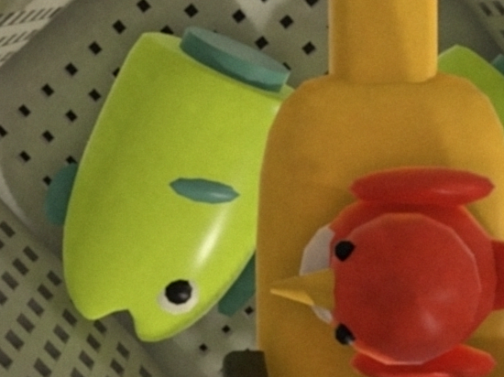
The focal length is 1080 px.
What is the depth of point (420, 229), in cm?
12.7
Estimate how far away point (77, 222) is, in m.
0.266
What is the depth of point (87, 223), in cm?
26.3
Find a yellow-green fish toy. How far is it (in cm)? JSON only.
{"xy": [165, 124], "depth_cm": 25.0}
